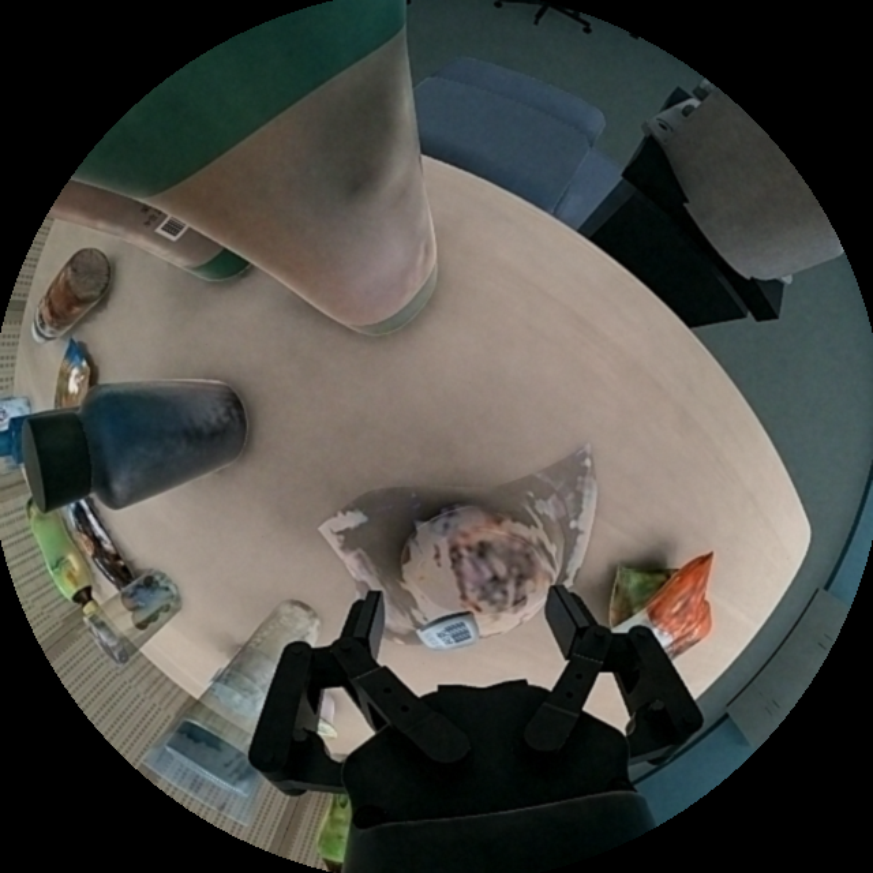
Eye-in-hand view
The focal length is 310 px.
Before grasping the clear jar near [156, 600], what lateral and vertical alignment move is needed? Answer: 10.7 inches to the left, 2.7 inches down
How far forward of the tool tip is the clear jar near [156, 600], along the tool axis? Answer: 0.6 inches
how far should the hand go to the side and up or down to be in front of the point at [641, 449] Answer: 4.6 inches to the right, 2.9 inches up
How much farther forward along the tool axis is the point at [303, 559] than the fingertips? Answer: 1.6 inches
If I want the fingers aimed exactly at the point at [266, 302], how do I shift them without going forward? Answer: 4.8 inches to the left, 6.5 inches up
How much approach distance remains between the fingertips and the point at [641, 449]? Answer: 1.3 inches
